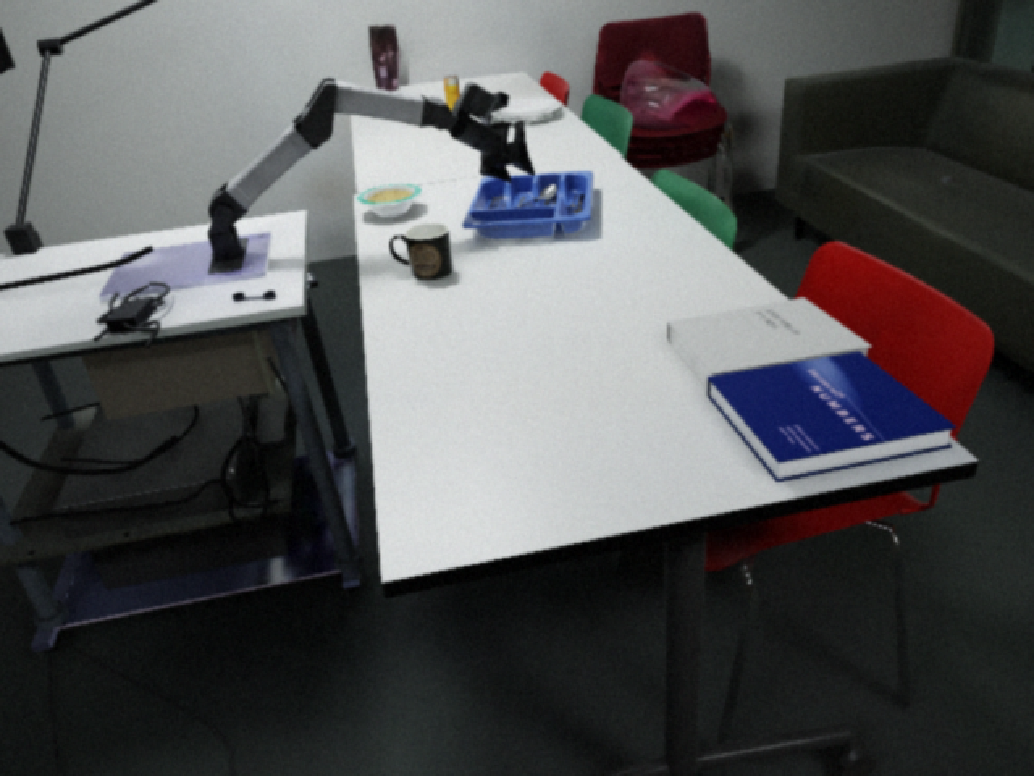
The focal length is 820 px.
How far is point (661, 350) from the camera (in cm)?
132.6
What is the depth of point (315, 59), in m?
3.40
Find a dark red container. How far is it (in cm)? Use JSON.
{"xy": [385, 55], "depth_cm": 334.1}
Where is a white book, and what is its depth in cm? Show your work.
Location: (764, 341)
Edges: (680, 356), (845, 326)
Size in pixels = sqrt((845 - 680)^2 + (356 - 326)^2) = 168 px
Physical size ≈ 25.6 cm
Depth = focal length * physical size / size in pixels = 820 * 25.6 / 168 = 125.0 cm
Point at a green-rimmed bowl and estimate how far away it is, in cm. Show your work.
Location: (385, 210)
Edges: (358, 203), (416, 197)
Size in pixels = sqrt((416 - 358)^2 + (203 - 197)^2) = 58 px
Physical size ≈ 14.2 cm
Depth = focal length * physical size / size in pixels = 820 * 14.2 / 58 = 200.8 cm
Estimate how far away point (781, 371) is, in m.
1.18
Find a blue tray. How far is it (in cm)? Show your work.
Location: (524, 227)
Edges: (468, 209), (592, 201)
Size in pixels = sqrt((592 - 468)^2 + (209 - 201)^2) = 124 px
Physical size ≈ 28.2 cm
Depth = focal length * physical size / size in pixels = 820 * 28.2 / 124 = 186.5 cm
